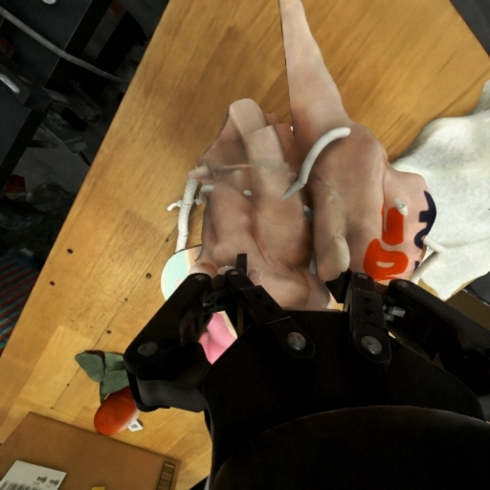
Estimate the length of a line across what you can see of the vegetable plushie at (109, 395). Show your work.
Actual span ≈ 15.8 cm
Opposite edges: (98, 354), (120, 431)
Span in the image = √((120 - 98)² + (431 - 354)²) = 80 px
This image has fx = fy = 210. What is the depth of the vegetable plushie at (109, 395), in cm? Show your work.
Distance = focal length · actual span / span in the image = 210 · 15.8 / 80 = 41.5 cm
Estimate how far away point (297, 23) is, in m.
0.138
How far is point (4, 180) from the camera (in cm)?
30.3
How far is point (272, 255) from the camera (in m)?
0.157
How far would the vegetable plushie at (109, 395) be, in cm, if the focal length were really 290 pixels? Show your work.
Distance = focal length · actual span / span in the image = 290 · 15.8 / 80 = 57.3 cm
